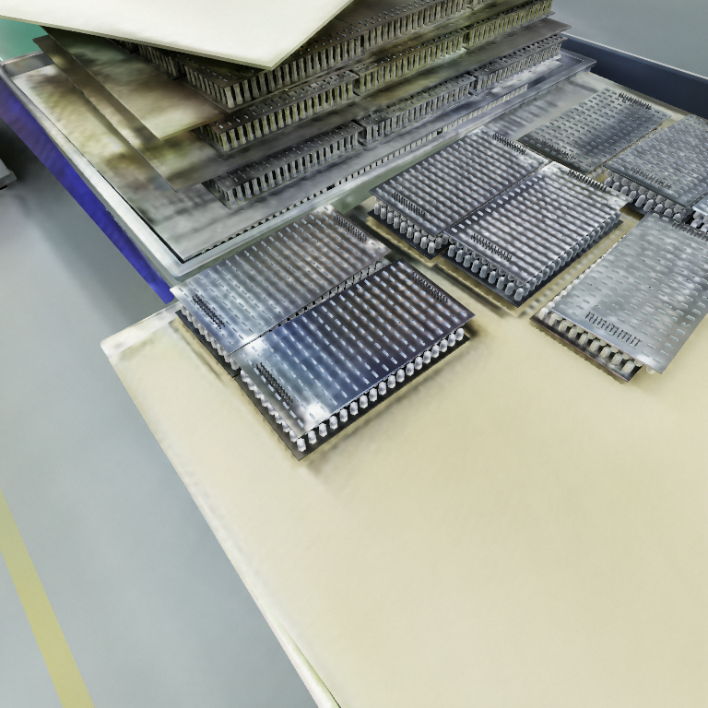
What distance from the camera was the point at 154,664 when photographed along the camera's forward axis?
86.4 cm

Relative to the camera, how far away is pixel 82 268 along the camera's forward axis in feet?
4.95

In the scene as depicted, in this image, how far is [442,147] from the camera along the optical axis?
44.9 centimetres

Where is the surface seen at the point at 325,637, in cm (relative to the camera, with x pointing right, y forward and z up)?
(-1.2, 21.1, -12.5)

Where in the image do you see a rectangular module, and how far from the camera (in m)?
(640,315), 0.286 m

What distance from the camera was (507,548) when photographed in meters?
0.23

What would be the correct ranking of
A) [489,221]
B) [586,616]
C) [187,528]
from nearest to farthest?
[586,616] → [489,221] → [187,528]

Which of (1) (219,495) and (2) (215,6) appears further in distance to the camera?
(2) (215,6)

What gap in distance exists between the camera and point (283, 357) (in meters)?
0.28

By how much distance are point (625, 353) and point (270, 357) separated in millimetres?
202

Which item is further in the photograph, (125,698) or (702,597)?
(125,698)

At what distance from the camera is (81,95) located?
513mm

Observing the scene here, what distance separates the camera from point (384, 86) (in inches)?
16.91

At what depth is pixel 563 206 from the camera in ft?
1.15

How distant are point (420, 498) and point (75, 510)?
1.05 m

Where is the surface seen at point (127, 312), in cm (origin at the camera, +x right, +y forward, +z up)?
(-65.7, 139.1, 12.2)

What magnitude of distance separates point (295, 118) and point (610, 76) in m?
0.44

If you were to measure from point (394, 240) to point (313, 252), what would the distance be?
7.2 centimetres
